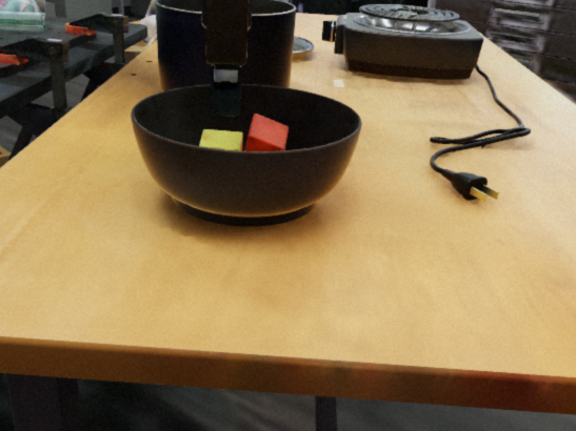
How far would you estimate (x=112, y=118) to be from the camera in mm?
664

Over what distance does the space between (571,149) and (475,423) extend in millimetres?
842

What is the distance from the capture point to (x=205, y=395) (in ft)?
4.440

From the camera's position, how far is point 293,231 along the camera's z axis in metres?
0.455

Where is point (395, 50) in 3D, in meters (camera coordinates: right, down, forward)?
(0.145, -0.222, 0.861)

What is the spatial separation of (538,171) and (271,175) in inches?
11.92

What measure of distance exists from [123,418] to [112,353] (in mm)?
1038

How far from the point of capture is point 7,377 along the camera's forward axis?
436 mm

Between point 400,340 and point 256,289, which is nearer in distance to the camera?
point 400,340

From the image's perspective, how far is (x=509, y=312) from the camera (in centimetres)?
37.7

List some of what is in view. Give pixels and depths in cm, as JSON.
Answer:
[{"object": "power cord", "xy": [461, 181], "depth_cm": 52.0}, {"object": "black stove", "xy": [429, 45], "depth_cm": 85.3}]

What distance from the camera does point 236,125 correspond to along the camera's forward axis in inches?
22.05

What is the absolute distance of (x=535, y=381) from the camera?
0.325 meters

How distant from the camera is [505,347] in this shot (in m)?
0.346

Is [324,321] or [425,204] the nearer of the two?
[324,321]

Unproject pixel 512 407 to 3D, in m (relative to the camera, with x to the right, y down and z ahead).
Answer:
(0.117, 0.100, 0.332)

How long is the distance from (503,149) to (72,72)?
567 millimetres

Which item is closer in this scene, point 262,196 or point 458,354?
point 458,354
